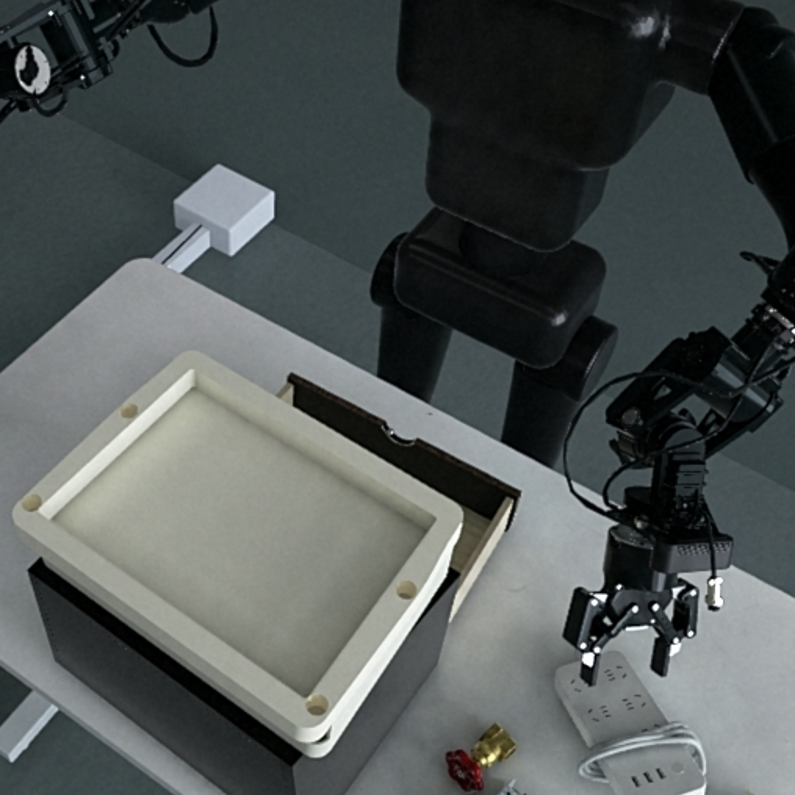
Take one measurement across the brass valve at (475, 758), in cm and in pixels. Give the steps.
Real size ≈ 7.7 cm
Endpoints: (454, 780), (505, 730)
Size in the image = √((505 - 454)² + (780 - 730)²) = 71 px
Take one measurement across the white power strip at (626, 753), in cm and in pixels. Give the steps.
Real size ≈ 9.9 cm
Endpoints: (597, 780), (666, 718)
Size in the image = √((666 - 597)² + (780 - 718)²) = 93 px
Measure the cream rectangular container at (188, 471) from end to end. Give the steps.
Real size ≈ 36.2 cm
Endpoints: (98, 427), (400, 643)
Size in the image = √((400 - 98)² + (643 - 427)²) = 371 px
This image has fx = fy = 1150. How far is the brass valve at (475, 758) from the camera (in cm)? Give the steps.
Distance from the camera = focal length × real size / size in the image = 1150 × 7.7 / 71 = 124.7 cm
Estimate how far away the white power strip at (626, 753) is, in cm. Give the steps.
Distance from the camera = focal length × real size / size in the image = 1150 × 9.9 / 93 = 122.4 cm
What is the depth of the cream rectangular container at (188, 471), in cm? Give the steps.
Distance from the camera = focal length × real size / size in the image = 1150 × 36.2 / 371 = 112.2 cm
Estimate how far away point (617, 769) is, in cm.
117.7
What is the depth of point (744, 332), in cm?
111.9
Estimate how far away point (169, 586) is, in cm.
106.2
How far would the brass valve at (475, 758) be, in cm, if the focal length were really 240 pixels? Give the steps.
Distance from the camera = focal length × real size / size in the image = 240 × 7.7 / 71 = 26.0 cm
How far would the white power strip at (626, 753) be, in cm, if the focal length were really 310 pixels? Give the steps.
Distance from the camera = focal length × real size / size in the image = 310 × 9.9 / 93 = 33.0 cm
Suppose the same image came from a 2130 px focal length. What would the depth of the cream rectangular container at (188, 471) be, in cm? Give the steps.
Distance from the camera = focal length × real size / size in the image = 2130 × 36.2 / 371 = 207.8 cm
